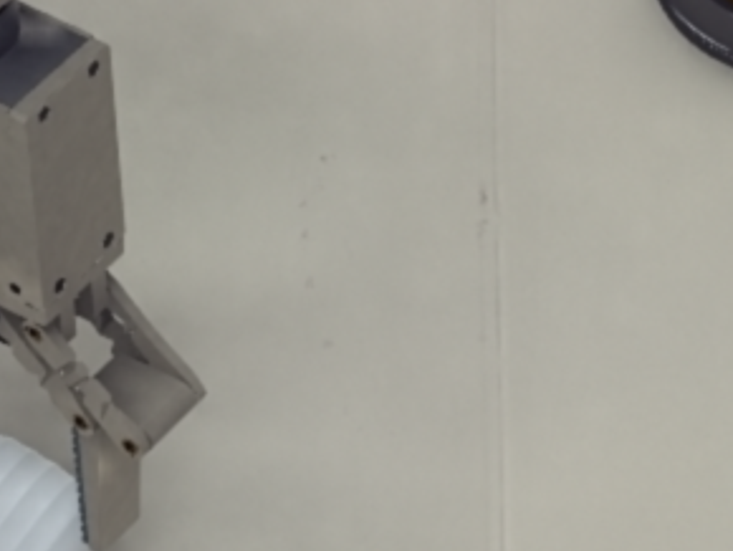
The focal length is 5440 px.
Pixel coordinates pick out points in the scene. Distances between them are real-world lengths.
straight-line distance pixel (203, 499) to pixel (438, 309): 0.3 ft
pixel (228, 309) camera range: 5.8 ft
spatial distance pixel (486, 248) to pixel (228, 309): 0.3 ft
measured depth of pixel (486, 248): 5.8 ft
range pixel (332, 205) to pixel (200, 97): 0.2 ft
